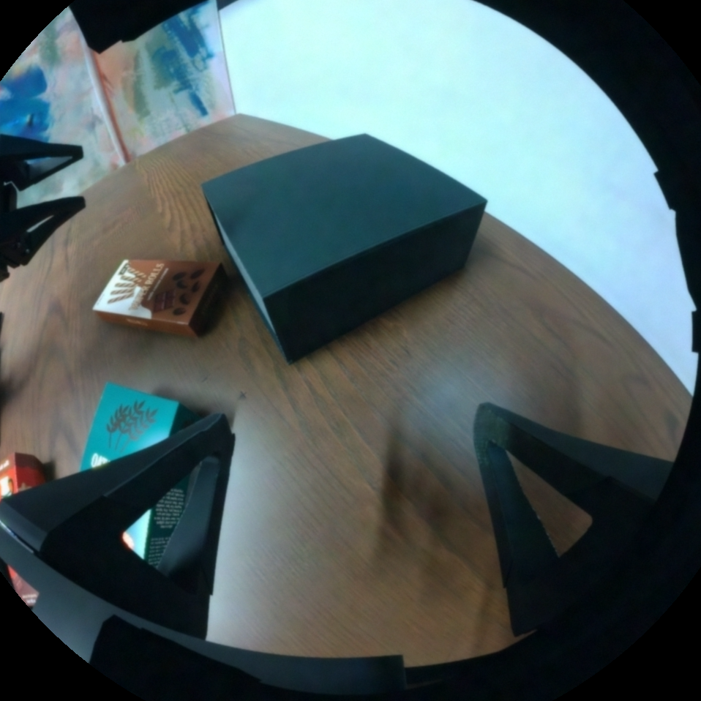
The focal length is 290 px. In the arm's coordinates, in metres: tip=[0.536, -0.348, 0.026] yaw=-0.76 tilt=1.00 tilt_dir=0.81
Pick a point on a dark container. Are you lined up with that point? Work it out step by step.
Dark container: at (301, 207)
Where the gripper would land if lowered vertically: (352, 463)
Gap right in the picture ≈ -0.030 m
Gap up in the picture ≈ 0.164 m
Picture right, in the arm's axes = (cos(yaw), sin(yaw)) = (cos(-0.76), sin(-0.76)) = (0.725, -0.689)
Picture up, in the arm's axes = (-sin(yaw), cos(yaw)) = (0.689, 0.725)
Move = gap right · picture right + gap up · picture up = -0.030 · (0.725, -0.689) + 0.164 · (0.689, 0.725) = (0.091, 0.140) m
New position = tip + move = (0.536, -0.348) + (0.091, 0.140) = (0.627, -0.208) m
Distance to move = √(0.091² + 0.140²) = 0.167 m
Lined up (within 0.02 m)? 0.167 ≥ 0.02, so no
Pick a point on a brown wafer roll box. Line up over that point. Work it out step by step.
Brown wafer roll box: at (171, 294)
Where the gripper would land if lowered vertically: (352, 463)
Gap right in the picture ≈ -0.163 m
Gap up in the picture ≈ 0.139 m
Picture right, in the arm's axes = (cos(yaw), sin(yaw)) = (cos(-0.76), sin(-0.76)) = (0.725, -0.689)
Picture up, in the arm's axes = (-sin(yaw), cos(yaw)) = (0.689, 0.725)
Move = gap right · picture right + gap up · picture up = -0.163 · (0.725, -0.689) + 0.139 · (0.689, 0.725) = (-0.022, 0.213) m
New position = tip + move = (0.536, -0.348) + (-0.022, 0.213) = (0.514, -0.135) m
Distance to move = √((-0.022)² + 0.213²) = 0.214 m
Lined up before the move (within 0.02 m)? 0.214 ≥ 0.02, so no
